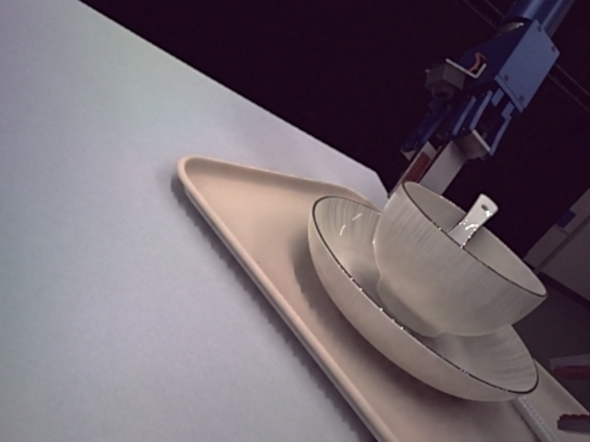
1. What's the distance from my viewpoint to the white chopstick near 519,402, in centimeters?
36.6 centimetres
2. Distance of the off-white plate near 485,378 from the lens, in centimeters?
34.5 centimetres
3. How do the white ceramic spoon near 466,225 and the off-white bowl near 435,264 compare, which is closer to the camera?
The off-white bowl
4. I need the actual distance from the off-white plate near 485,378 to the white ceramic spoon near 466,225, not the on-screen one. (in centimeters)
10.8 centimetres
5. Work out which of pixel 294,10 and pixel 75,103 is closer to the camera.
Pixel 75,103
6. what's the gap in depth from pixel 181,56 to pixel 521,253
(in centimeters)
50.0 centimetres
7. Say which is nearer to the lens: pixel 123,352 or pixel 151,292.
Pixel 123,352
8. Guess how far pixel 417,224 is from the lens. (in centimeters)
31.3 centimetres
